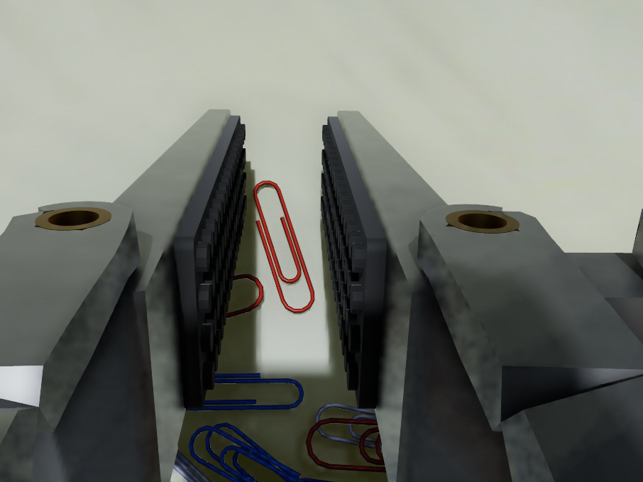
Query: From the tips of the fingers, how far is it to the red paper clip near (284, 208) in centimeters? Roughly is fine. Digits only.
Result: 2
